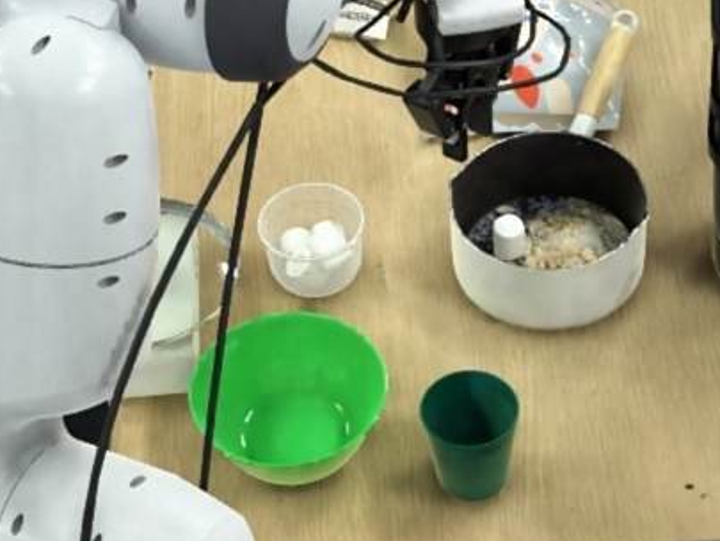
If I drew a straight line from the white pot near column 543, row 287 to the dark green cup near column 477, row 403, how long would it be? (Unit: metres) 0.12
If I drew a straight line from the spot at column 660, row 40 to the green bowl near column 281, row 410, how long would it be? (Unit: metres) 0.55
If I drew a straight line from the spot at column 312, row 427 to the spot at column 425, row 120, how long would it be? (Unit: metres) 0.27
